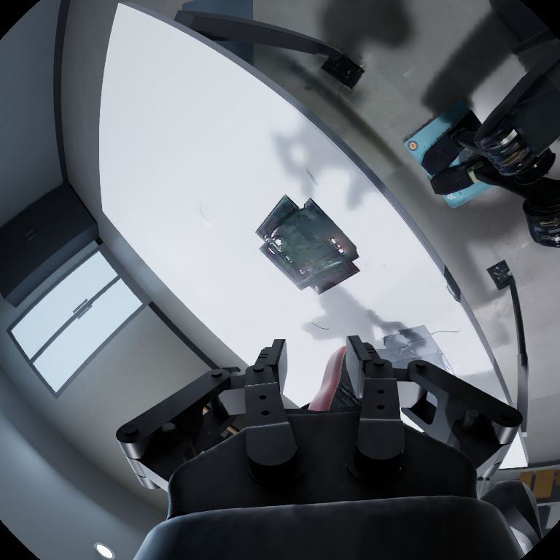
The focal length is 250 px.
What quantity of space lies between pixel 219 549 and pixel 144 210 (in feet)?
2.12

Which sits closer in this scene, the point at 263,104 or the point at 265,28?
the point at 263,104

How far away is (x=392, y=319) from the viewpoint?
0.35m

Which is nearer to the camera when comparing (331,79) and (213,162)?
(213,162)

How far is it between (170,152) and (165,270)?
0.39 meters

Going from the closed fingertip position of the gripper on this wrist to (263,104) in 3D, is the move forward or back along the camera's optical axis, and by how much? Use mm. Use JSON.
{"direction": "forward", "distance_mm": 96}

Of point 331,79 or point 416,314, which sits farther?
point 331,79

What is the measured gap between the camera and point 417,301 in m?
0.30

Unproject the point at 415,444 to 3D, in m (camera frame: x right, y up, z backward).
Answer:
(0.038, -0.046, -0.054)

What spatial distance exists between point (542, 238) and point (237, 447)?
20.45 inches

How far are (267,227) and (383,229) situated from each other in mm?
167

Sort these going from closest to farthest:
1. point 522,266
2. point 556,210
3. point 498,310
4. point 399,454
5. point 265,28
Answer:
point 399,454 < point 556,210 < point 265,28 < point 522,266 < point 498,310

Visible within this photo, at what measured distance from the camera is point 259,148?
0.28m

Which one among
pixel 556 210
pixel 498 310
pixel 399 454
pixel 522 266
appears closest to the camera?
pixel 399 454

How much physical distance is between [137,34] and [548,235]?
75.3 centimetres

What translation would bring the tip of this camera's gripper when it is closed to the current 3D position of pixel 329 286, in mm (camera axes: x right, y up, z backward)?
(51, 36, -229)

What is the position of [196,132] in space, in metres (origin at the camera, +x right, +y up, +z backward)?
(-0.122, 0.216, -0.314)

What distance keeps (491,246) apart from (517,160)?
68.5 centimetres

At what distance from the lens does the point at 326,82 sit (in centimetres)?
70.1

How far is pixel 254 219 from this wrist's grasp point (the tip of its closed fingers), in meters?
0.27

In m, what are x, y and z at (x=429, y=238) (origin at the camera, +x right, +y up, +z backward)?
(0.591, 0.163, -0.879)

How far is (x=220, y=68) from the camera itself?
9.00 inches

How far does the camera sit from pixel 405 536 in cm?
1.4

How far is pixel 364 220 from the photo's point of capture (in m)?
0.28

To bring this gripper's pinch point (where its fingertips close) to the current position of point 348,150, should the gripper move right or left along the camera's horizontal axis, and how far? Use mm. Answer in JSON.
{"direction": "right", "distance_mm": 52}

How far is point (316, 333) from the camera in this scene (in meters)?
0.47

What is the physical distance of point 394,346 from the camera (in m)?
0.38
